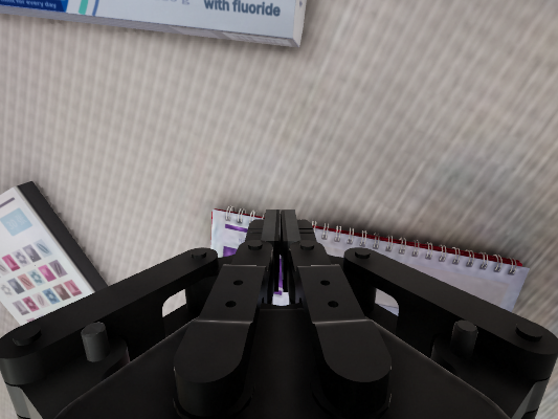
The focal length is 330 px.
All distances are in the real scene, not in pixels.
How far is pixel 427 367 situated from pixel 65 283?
288mm

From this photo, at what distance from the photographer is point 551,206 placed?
0.20 meters

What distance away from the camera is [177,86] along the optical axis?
21.3 centimetres

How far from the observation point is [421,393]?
6.2cm

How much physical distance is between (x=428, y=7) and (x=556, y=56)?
0.07m

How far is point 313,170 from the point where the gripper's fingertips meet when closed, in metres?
0.07

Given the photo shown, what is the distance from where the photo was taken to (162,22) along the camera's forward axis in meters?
0.17

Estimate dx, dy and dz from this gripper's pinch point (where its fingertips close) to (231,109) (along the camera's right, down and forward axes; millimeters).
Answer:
(-30, -75, 57)

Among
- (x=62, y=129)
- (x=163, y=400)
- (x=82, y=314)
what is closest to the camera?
(x=163, y=400)

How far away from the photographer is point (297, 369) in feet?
0.22

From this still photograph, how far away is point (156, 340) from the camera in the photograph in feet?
0.31

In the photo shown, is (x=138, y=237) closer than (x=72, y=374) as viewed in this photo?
No

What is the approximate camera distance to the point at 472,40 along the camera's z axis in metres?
0.17

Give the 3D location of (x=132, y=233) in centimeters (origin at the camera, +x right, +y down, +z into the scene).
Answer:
(-11.4, 1.8, 26.3)

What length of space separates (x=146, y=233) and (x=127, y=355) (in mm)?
192

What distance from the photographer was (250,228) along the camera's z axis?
0.14m

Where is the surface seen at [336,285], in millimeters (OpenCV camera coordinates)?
(15, 19, 85)

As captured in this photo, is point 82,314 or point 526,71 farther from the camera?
point 526,71

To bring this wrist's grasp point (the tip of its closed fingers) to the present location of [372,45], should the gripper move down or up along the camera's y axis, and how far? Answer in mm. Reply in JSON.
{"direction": "up", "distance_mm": 102}

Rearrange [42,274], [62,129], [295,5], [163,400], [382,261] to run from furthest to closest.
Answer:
[42,274] → [62,129] → [295,5] → [382,261] → [163,400]

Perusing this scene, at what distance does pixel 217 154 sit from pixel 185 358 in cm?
18.0

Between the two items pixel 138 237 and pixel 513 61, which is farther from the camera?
pixel 138 237

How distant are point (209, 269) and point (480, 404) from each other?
0.252 feet

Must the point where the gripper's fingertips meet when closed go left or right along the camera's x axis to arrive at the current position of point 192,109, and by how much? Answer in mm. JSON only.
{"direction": "left", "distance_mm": 57}

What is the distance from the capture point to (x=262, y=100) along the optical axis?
20.6cm

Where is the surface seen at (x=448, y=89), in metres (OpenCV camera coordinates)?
(0.094, -0.067, 0.184)

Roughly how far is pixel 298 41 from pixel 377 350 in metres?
0.17
